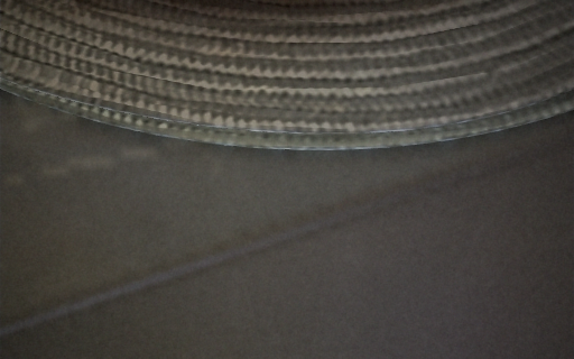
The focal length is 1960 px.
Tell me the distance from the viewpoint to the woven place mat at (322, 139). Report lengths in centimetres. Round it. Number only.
51
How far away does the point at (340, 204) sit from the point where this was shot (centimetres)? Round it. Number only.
50
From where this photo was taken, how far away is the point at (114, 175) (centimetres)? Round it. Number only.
51
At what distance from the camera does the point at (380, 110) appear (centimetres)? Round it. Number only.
52
